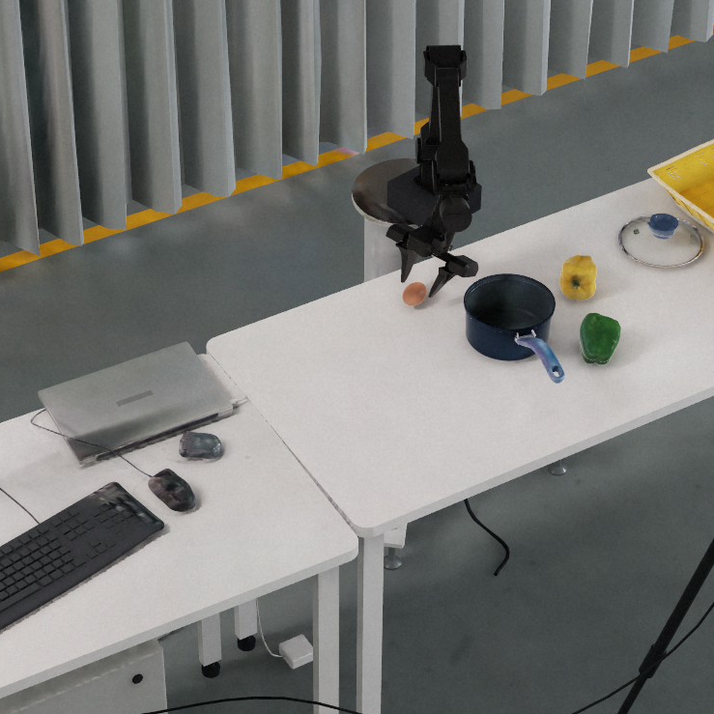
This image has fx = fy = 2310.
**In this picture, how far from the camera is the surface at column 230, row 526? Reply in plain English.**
It's about 4.04 metres away.

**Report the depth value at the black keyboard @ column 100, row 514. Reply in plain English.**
4.03 metres.

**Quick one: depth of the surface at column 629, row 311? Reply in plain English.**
Roughly 4.50 metres.

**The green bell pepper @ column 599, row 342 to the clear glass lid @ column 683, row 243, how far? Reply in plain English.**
Close to 0.39 metres.

